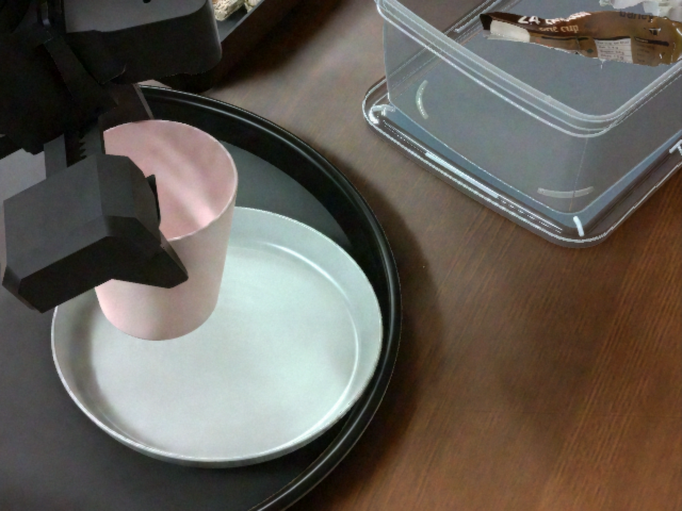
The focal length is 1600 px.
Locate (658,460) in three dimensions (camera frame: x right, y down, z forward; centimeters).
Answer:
(17.4, 11.3, 87.9)

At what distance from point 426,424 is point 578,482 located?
0.292 feet

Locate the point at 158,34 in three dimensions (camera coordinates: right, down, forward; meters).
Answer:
(-0.071, -0.086, 0.623)

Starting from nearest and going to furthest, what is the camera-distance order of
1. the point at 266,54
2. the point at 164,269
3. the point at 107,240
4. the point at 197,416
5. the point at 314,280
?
the point at 107,240 → the point at 164,269 → the point at 197,416 → the point at 314,280 → the point at 266,54

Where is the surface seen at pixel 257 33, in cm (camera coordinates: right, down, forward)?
(-5.7, -15.1, 108.6)

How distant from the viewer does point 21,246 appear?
0.612 meters

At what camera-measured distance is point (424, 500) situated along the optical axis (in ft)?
2.806

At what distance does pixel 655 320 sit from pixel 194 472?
0.291m

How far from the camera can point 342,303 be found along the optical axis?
0.935m

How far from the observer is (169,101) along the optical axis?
1.026 metres

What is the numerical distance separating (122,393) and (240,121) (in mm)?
216

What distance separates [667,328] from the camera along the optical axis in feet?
3.094

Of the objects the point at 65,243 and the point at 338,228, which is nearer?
the point at 65,243

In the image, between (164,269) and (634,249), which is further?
(634,249)

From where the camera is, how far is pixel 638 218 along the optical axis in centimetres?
100.3

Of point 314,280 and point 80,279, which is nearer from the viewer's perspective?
point 80,279

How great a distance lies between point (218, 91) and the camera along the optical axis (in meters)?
1.067

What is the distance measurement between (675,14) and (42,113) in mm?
562

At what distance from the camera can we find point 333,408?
0.884m

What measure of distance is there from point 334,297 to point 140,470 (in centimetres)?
16.0

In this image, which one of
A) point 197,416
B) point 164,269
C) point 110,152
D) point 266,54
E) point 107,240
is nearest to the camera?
point 107,240

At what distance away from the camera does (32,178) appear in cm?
99.8

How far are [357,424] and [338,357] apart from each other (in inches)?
2.46
